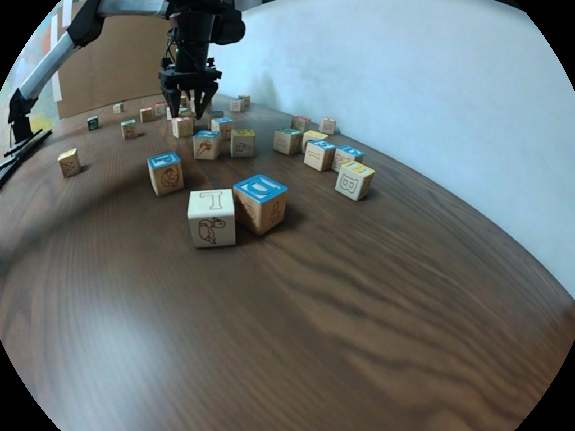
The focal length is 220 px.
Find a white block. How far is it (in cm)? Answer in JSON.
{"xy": [211, 218], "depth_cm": 13.0}
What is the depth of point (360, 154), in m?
0.26
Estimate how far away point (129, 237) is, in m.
0.14
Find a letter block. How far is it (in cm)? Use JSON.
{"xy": [262, 215], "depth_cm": 15.1}
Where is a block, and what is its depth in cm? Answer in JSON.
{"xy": [319, 159], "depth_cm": 26.3}
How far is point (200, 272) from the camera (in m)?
0.13
